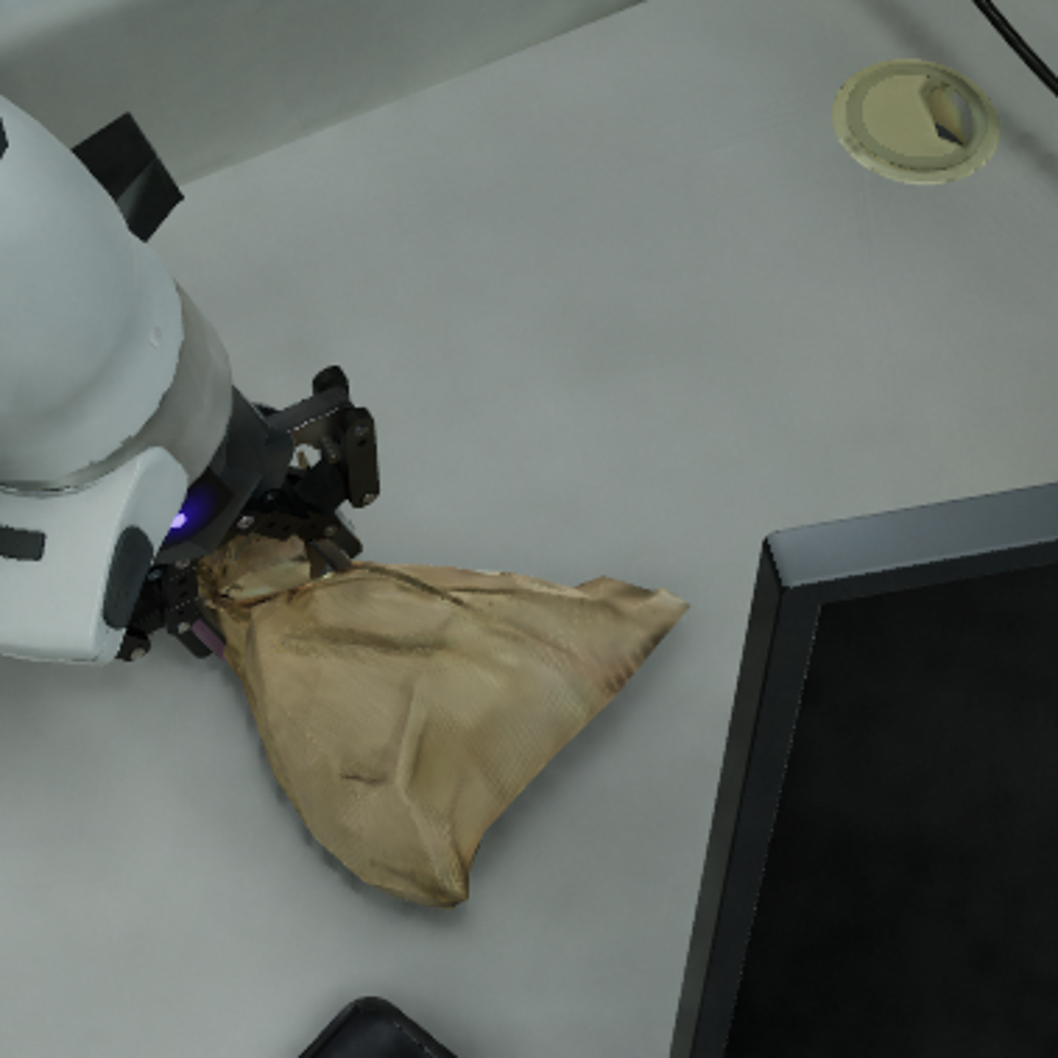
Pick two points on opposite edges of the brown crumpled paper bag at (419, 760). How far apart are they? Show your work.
True size ≈ 12.1 cm
Opposite edges: (402, 898), (445, 567)
Size in pixels = √((445 - 402)² + (898 - 567)²) = 334 px
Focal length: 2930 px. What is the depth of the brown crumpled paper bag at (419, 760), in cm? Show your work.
Distance from the camera = focal length · true size / size in pixels = 2930 · 12.1 / 334 = 106.1 cm
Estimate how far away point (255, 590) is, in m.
1.08
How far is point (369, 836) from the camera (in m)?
1.03
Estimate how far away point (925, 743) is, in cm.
59.2
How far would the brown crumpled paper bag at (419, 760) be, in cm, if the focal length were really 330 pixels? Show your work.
Distance from the camera = focal length · true size / size in pixels = 330 · 12.1 / 334 = 12.0 cm
